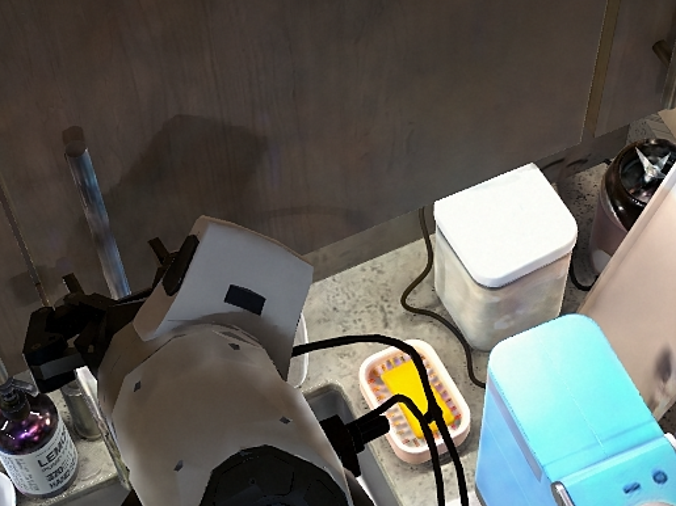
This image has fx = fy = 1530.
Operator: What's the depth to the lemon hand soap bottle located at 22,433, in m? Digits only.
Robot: 1.51
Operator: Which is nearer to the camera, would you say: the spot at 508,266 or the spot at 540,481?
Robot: spot at 540,481
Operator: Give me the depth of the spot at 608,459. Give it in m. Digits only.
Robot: 1.31
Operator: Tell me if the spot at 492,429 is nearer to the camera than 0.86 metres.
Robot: no
